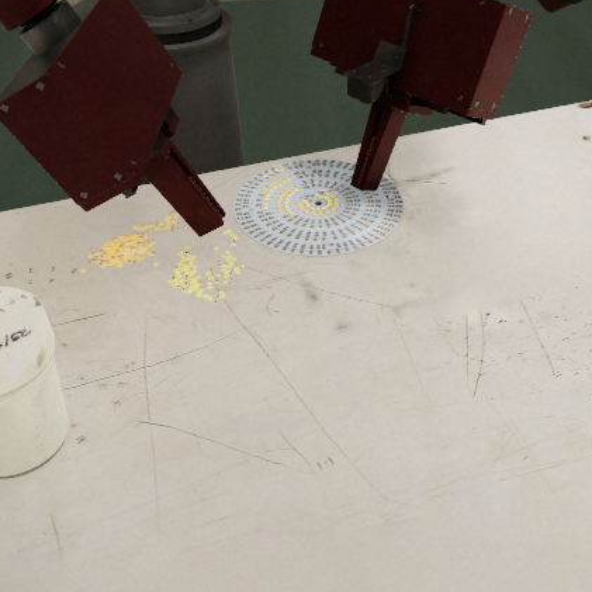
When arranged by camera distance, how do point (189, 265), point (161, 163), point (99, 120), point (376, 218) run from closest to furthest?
point (99, 120) < point (161, 163) < point (189, 265) < point (376, 218)

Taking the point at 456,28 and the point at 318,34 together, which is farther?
the point at 318,34

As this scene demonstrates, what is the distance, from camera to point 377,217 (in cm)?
63.0

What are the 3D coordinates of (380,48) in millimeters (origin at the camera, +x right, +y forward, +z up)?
(65, 599, 192)

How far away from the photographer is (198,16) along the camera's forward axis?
3.168 ft

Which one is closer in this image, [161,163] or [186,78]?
[161,163]

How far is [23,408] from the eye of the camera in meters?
0.425

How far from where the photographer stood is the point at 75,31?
0.484 meters

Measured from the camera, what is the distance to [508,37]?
554mm

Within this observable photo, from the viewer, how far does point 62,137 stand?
46.0 centimetres

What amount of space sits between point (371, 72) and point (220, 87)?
0.467 meters

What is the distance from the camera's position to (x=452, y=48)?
564mm

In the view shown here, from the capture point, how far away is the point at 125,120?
493 millimetres

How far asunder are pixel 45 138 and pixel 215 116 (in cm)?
59.2

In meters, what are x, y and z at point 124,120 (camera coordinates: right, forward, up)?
(-0.107, 0.491, 0.110)

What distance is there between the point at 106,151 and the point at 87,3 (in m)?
0.143

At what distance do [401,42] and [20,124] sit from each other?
291mm

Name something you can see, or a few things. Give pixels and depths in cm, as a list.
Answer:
- white jar (4, 419): 42.3 cm
- pale blue round disc (335, 222): 62.6 cm
